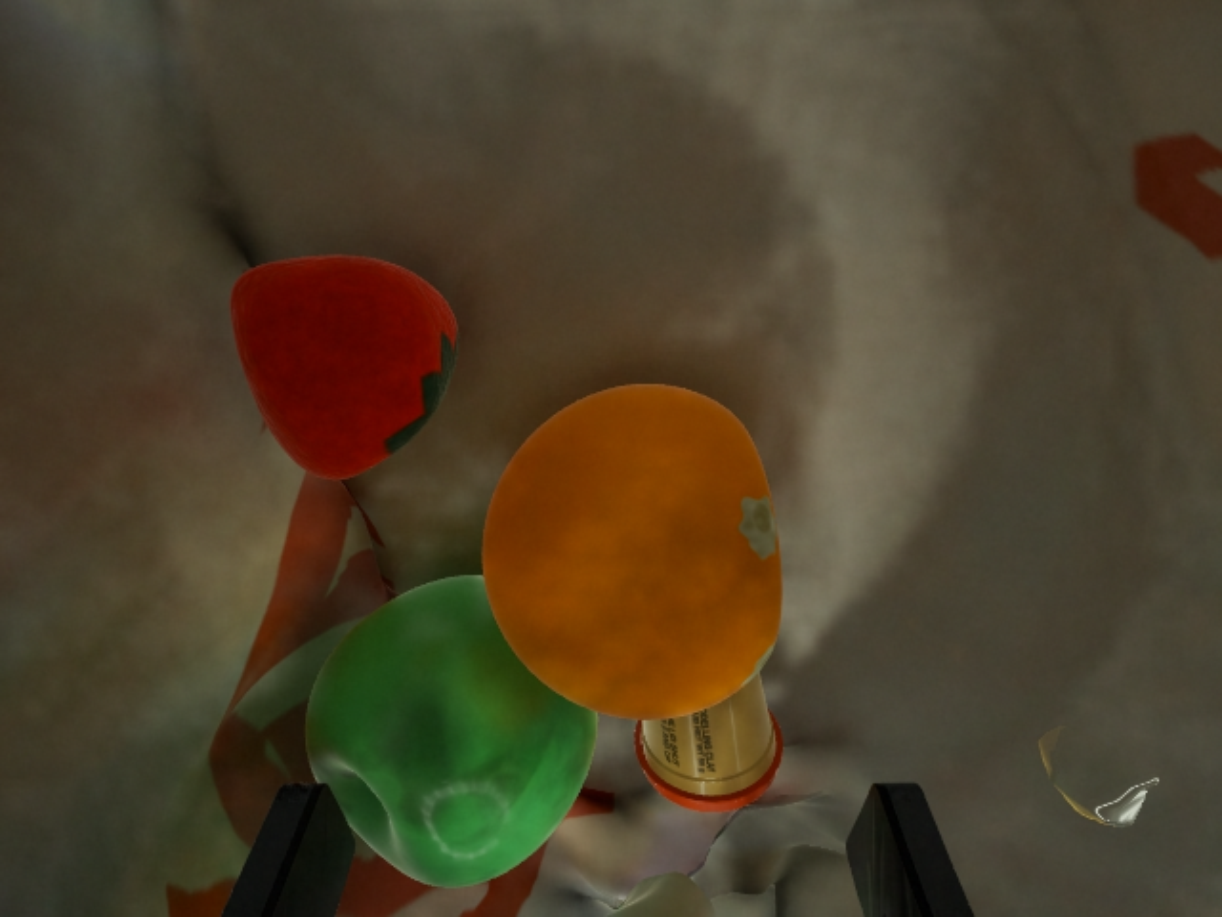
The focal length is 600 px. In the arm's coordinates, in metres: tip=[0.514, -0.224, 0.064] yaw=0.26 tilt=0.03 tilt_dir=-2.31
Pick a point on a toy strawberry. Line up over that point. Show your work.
Toy strawberry: at (329, 350)
Where the gripper would land: (604, 695)
Gap right in the picture ~ -0.048 m
Gap up in the picture ~ 0.061 m
Picture right, in the arm's axes = (cos(yaw), sin(yaw)) = (cos(0.26), sin(0.26)) = (0.966, 0.257)
Picture up, in the arm's axes = (-sin(yaw), cos(yaw)) = (-0.257, 0.966)
Move = gap right * picture right + gap up * picture up = -0.048 * (0.966, 0.257) + 0.061 * (-0.257, 0.966) = (-0.062, 0.047) m
Goal = tip + move = (0.514, -0.224) + (-0.062, 0.047) = (0.452, -0.177) m
Length of the move = sqrt((-0.062)**2 + 0.047**2) = 0.078 m
Already lined up (within 0.02 m)? 0.078 >= 0.02, so no
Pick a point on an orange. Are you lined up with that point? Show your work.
Orange: at (611, 560)
Where the gripper would land: (604, 695)
Gap right in the picture ~ 0.000 m
Gap up in the picture ~ 0.029 m
Picture right, in the arm's axes = (cos(yaw), sin(yaw)) = (cos(0.26), sin(0.26)) = (0.966, 0.257)
Picture up, in the arm's axes = (-sin(yaw), cos(yaw)) = (-0.257, 0.966)
Move = gap right * picture right + gap up * picture up = 0.000 * (0.966, 0.257) + 0.029 * (-0.257, 0.966) = (-0.007, 0.028) m
Goal = tip + move = (0.514, -0.224) + (-0.007, 0.028) = (0.507, -0.196) m
Length of the move = sqrt((-0.007)**2 + 0.028**2) = 0.029 m
Lined up (within 0.02 m)? 0.029 >= 0.02, so no
